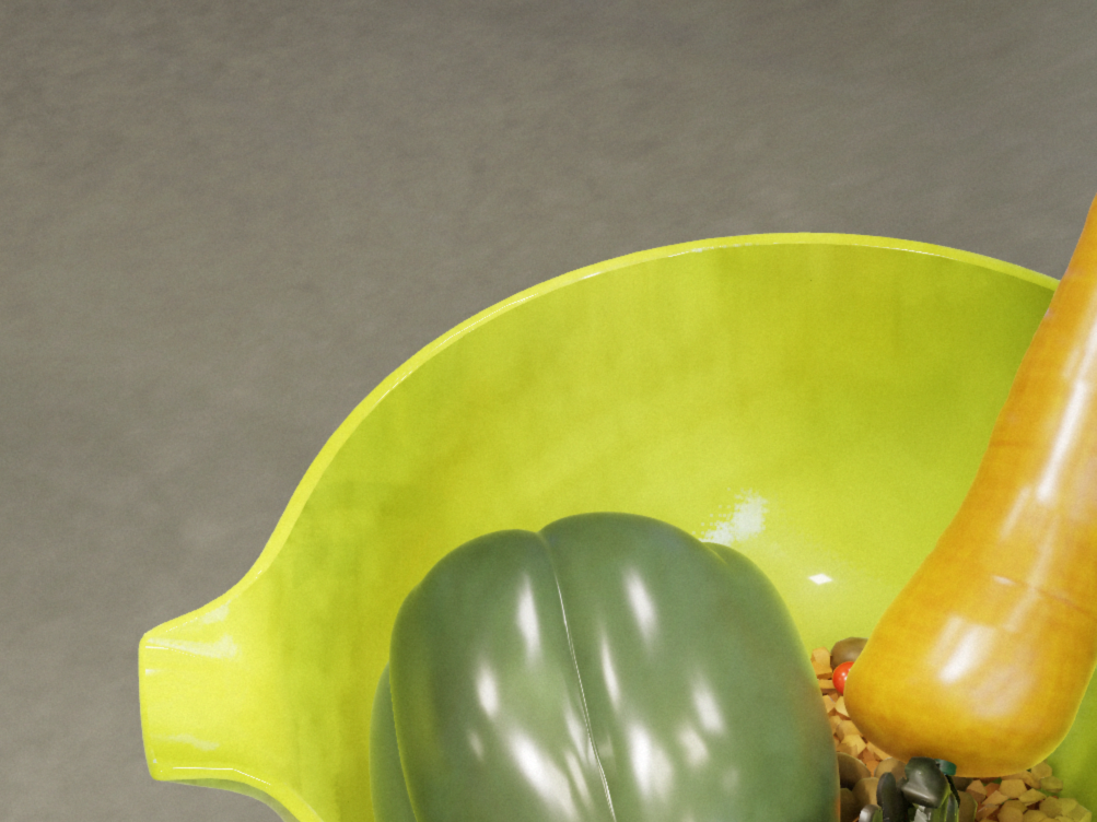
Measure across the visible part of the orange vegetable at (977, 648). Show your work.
True size ~ 3.7 cm
Opposite edges: (888, 606), (1082, 699)
Size in the image = sqrt((1082 - 888)**2 + (699 - 606)**2) = 215 px
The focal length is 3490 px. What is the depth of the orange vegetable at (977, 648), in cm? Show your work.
Depth = focal length * true size / size in the image = 3490 * 3.7 / 215 = 60.1 cm
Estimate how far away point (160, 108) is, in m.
0.83
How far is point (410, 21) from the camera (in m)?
0.84
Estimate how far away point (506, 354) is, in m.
0.65
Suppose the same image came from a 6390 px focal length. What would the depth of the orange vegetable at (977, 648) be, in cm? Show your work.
Depth = focal length * true size / size in the image = 6390 * 3.7 / 215 = 110.0 cm
